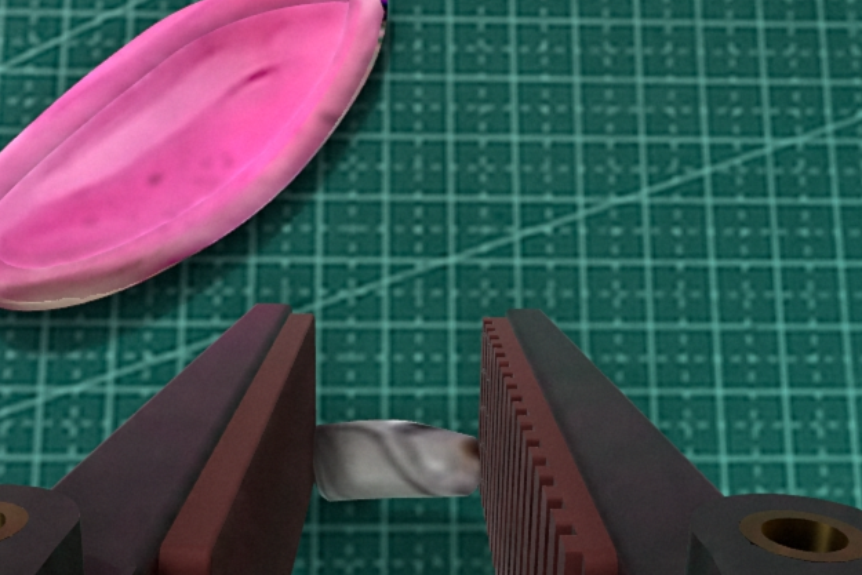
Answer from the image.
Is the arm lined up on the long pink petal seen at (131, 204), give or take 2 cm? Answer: no
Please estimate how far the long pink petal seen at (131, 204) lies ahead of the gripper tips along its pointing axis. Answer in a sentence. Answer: Along the tool axis, the long pink petal seen at (131, 204) sits beyond the tool tip by 27 mm.
